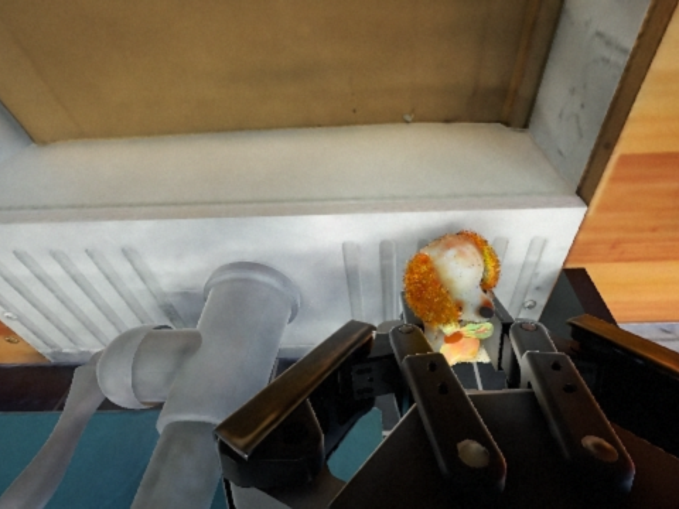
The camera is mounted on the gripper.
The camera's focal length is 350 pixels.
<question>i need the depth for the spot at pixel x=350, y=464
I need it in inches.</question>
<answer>The camera is 6.1 in from the spot at pixel x=350, y=464.</answer>
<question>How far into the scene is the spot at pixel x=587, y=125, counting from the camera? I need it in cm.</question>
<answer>Roughly 14.4 cm.</answer>
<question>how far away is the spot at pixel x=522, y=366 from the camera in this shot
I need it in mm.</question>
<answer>I'd estimate 100 mm.</answer>
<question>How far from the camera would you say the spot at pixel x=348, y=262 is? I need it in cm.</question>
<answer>I'd say 17.9 cm.</answer>
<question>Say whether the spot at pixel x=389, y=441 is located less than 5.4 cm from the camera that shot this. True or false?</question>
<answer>False.</answer>
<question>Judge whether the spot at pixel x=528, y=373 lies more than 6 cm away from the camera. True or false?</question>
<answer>True.</answer>
